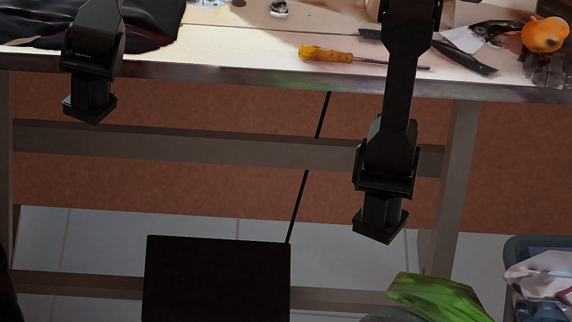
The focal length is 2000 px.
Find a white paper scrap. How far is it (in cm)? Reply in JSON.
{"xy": [452, 36], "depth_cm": 331.7}
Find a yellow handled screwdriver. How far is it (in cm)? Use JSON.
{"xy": [318, 52], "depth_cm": 321.9}
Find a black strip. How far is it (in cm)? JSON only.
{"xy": [437, 45], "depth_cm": 327.9}
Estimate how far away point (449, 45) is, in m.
3.279
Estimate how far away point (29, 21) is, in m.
3.209
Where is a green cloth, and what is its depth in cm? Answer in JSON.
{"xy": [459, 302], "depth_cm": 351.5}
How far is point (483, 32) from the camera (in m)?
3.316
